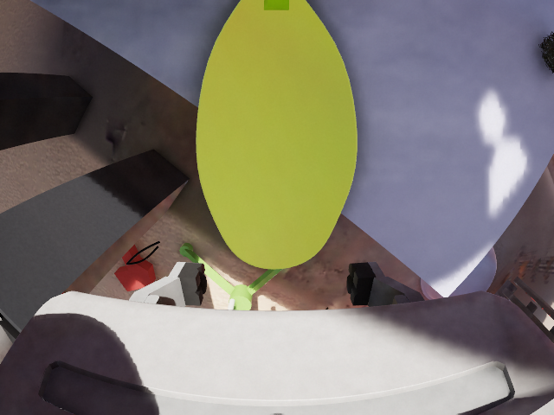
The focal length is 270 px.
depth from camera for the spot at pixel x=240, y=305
~0.72 m
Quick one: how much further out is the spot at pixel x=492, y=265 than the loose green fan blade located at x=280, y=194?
~0.57 m
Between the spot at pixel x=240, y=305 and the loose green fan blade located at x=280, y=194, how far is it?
~0.65 m
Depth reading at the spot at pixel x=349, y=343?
~0.07 m
